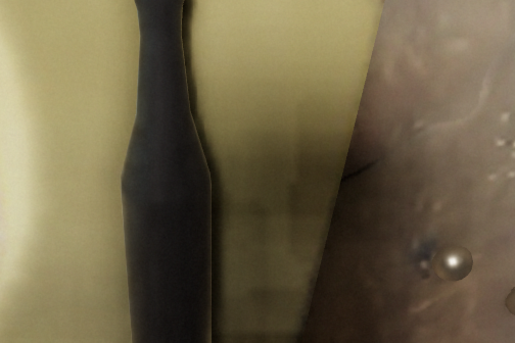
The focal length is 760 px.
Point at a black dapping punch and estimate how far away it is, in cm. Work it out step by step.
Location: (178, 223)
Edge pixels: (126, 151), (203, 151)
Span in the image = 203 - 126 = 77 px
Physical span ~ 1.0 cm
Depth = focal length * physical span / span in the image = 760 * 1.0 / 77 = 9.9 cm
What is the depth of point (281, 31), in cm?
10.2
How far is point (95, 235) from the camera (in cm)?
11.9
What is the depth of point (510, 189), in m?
0.121
